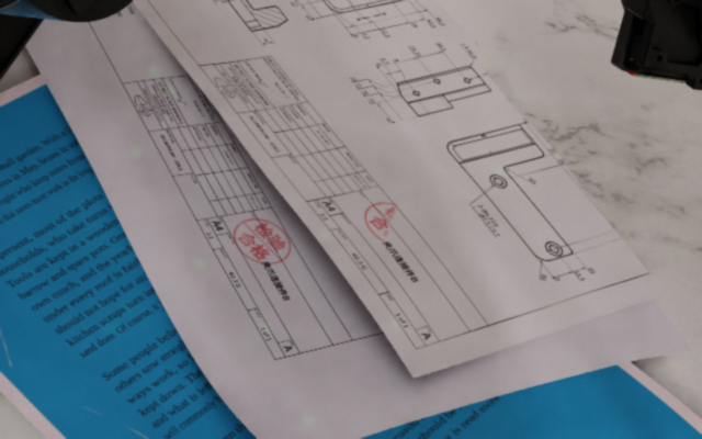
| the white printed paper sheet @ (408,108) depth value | 29.9 inches |
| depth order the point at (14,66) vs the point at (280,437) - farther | the point at (14,66) |
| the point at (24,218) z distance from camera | 25.6 inches |
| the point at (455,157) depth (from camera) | 29.3 inches |
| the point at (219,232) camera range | 26.5 inches |
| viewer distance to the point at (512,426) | 25.5 inches |
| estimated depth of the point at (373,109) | 29.5 inches |
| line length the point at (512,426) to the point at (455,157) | 5.6 inches |
